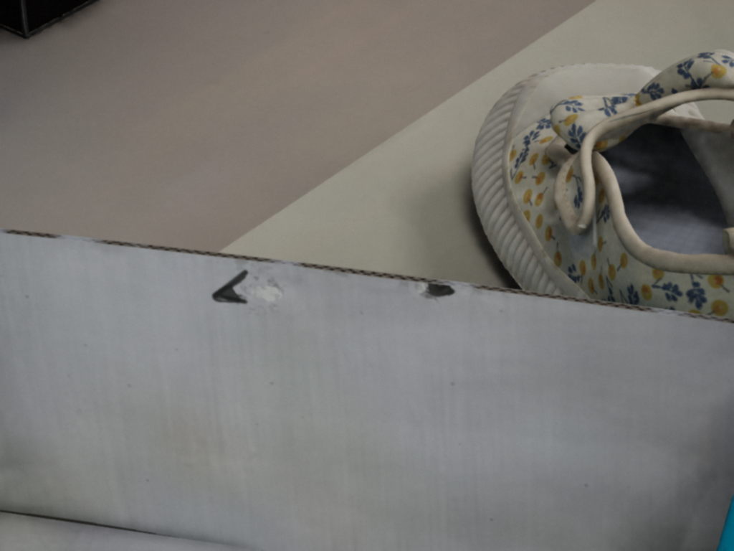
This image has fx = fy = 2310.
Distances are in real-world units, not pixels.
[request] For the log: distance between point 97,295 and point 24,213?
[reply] Approx. 19.8 centimeters
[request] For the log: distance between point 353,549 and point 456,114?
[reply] Approx. 24.0 centimeters
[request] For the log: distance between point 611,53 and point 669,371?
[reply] Approx. 31.0 centimeters
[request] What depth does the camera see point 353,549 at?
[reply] Approx. 62.4 centimeters
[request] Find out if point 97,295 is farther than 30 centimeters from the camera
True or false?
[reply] True
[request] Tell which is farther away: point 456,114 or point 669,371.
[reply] Point 456,114
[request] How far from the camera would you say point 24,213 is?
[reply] Approx. 79.1 centimeters
